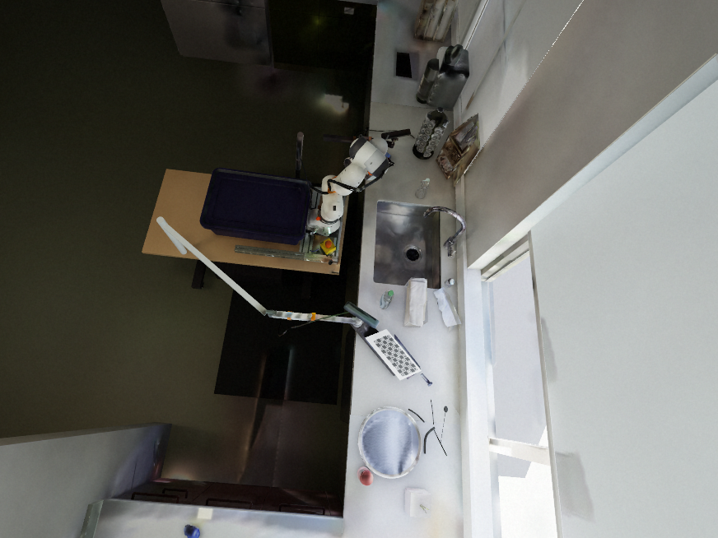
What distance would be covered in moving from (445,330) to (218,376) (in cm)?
169.4

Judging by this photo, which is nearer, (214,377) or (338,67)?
(214,377)

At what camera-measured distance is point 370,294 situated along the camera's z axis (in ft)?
7.640

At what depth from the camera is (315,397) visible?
2.914 meters

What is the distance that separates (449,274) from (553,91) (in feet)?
3.729

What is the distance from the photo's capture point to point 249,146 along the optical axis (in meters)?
3.550

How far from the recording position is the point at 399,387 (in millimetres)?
2177

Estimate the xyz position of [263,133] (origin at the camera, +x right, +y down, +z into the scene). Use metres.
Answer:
(-0.899, -1.273, 3.615)

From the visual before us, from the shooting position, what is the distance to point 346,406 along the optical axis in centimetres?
242.4

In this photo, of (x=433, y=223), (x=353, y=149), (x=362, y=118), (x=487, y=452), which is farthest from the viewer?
(x=362, y=118)

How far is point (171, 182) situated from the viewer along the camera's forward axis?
2463 mm

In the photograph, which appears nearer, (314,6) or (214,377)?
(214,377)

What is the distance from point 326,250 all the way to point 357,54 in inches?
91.93

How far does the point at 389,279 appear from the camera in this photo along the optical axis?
2549 mm

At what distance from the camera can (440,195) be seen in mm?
2611

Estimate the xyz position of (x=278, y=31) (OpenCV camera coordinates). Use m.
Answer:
(-0.731, -2.150, 3.465)

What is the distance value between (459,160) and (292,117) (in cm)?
195.3
